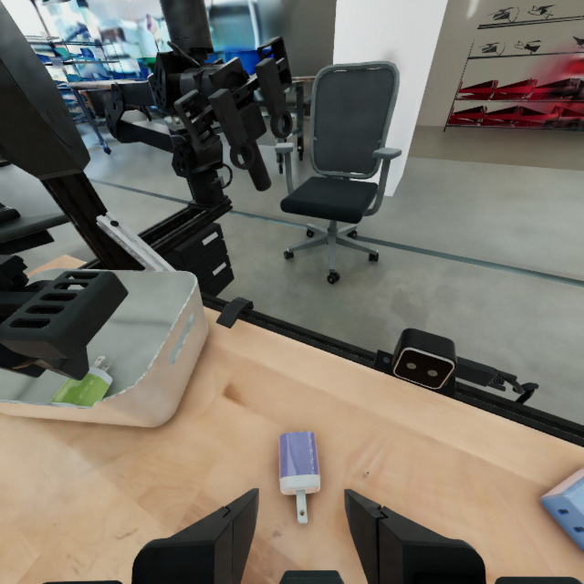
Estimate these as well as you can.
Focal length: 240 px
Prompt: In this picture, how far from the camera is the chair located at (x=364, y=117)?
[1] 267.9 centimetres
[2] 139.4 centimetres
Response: [2] 139.4 centimetres

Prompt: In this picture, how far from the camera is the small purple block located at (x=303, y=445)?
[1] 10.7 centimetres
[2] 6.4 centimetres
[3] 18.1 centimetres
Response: [3] 18.1 centimetres

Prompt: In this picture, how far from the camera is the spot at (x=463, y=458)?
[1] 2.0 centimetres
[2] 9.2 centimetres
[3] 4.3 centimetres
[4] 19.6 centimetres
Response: [4] 19.6 centimetres

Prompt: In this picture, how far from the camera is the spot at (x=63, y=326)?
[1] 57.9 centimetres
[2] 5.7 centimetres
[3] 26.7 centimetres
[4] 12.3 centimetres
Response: [4] 12.3 centimetres

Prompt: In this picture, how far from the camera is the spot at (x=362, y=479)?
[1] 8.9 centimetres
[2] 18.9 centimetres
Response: [2] 18.9 centimetres

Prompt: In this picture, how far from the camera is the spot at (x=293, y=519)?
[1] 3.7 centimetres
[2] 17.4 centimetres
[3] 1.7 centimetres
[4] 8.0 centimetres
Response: [2] 17.4 centimetres

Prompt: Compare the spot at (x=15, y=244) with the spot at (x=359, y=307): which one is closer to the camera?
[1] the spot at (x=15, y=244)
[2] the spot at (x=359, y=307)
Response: [1] the spot at (x=15, y=244)

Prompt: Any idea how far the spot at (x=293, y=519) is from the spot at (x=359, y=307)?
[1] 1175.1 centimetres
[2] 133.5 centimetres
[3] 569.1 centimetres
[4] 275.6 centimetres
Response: [2] 133.5 centimetres

